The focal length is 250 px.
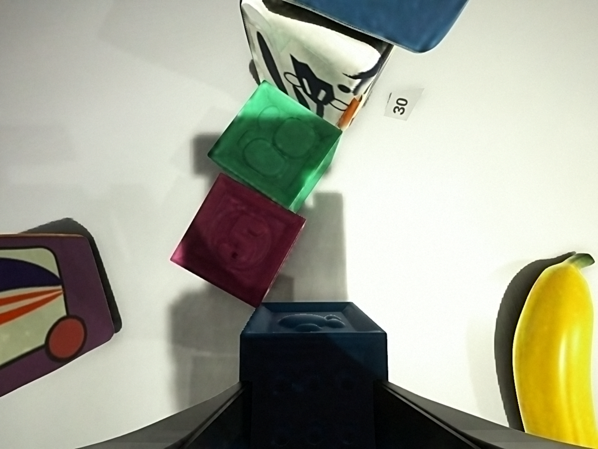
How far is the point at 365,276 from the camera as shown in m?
0.182

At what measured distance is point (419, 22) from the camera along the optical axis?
0.312ft

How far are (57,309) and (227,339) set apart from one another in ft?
0.328

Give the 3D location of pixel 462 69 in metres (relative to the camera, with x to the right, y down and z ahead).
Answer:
(0.131, -0.124, 0.196)

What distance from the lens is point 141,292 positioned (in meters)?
0.181

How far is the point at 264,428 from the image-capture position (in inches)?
3.50

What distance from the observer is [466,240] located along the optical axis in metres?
0.185

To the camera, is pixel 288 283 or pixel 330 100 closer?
pixel 330 100

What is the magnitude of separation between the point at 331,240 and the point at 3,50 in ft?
0.994

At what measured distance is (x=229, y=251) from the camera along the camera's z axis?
0.132 m

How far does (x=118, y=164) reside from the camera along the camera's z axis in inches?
7.45

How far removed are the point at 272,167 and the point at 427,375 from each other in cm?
18.1

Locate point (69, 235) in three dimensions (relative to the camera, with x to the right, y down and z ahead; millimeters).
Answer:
(-157, 7, 168)

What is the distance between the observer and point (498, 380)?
0.579ft

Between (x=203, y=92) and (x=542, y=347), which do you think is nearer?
(x=542, y=347)
